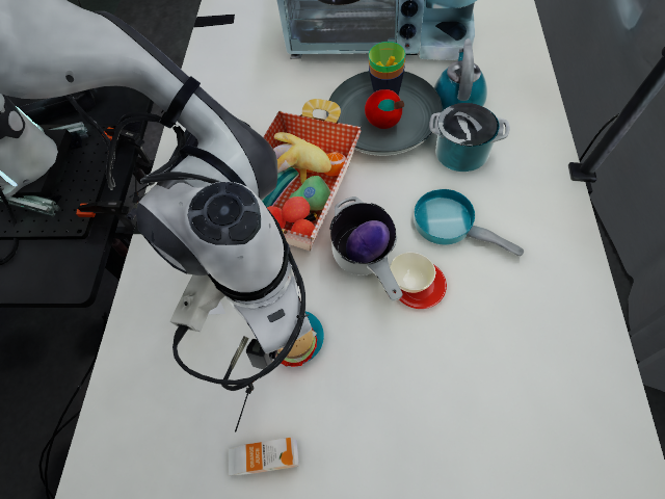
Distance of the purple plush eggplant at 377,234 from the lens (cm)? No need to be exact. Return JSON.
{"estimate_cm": 80}
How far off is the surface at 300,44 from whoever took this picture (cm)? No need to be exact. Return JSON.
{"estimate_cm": 110}
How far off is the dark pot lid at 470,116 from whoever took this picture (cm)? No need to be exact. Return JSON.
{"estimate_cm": 88}
